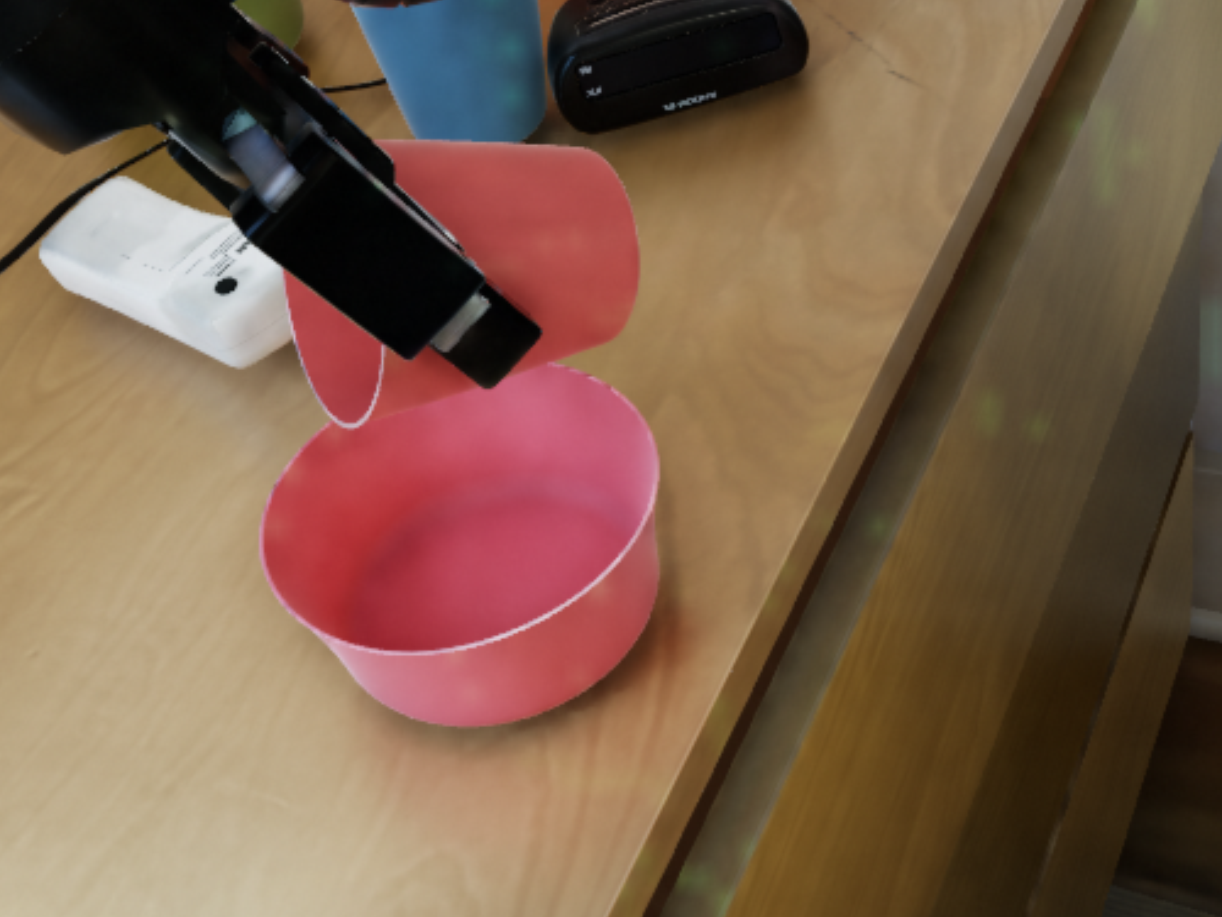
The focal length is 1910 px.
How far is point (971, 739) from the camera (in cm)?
77.6
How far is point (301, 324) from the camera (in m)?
0.539
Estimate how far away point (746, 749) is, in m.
0.588
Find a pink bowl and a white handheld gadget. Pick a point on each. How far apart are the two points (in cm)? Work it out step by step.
Pink bowl: pixel (487, 556), depth ≈ 60.2 cm
White handheld gadget: pixel (206, 292), depth ≈ 66.7 cm
Difference in the image plane ≈ 13.5 cm
Depth difference = 66.7 - 60.2 = 6.5 cm
Distance = √(difference in the image plane² + depth difference²) = √(13.5² + 6.5²) = 15.0 cm
